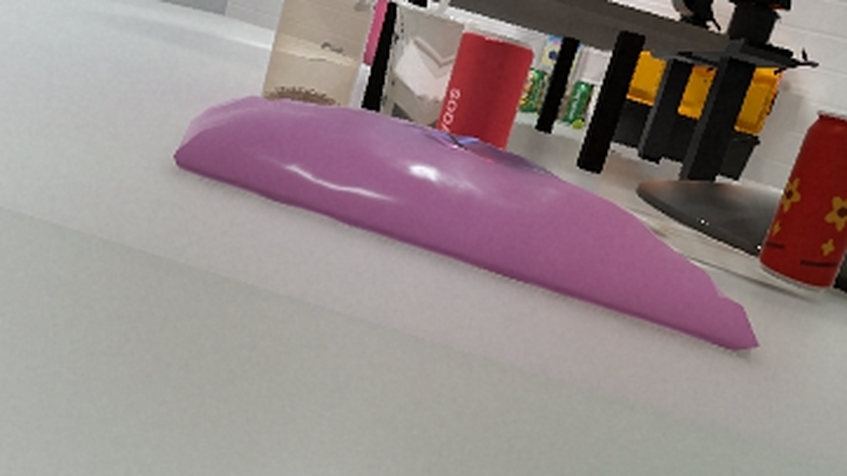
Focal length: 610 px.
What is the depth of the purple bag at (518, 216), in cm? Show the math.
True size ≈ 32.7 cm
Edges: (199, 112), (712, 280)
Apparent size = √((712 − 199)² + (280 − 112)²) = 540 px
Distance = focal length × true size / apparent size = 610 × 32.7 / 540 = 36.9 cm
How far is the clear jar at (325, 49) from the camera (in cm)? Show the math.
True size ≈ 8.7 cm
Edges: (274, 37), (363, 59)
Apparent size = √((363 − 274)² + (59 − 37)²) = 92 px
Distance = focal length × true size / apparent size = 610 × 8.7 / 92 = 57.7 cm
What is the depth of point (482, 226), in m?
0.336
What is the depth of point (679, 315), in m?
0.314
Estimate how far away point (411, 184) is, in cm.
35.3
